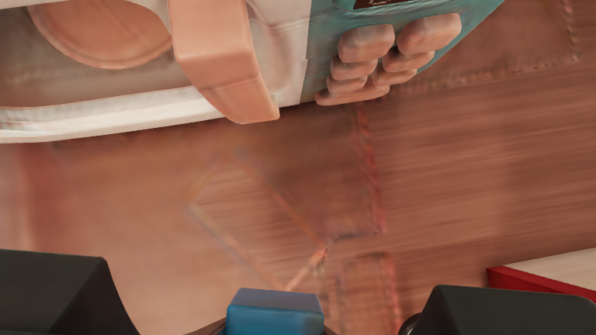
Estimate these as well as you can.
From where the picture was taken, point [579, 44] is about 9 inches away.
The camera sees point [369, 5] at a depth of 4 inches.
By my estimate, point [203, 194] is 9 inches from the camera.
The range from the camera to point [538, 255] is 9 inches.
The 3D distance between point [27, 155] and point [369, 5] comes to 8 inches.
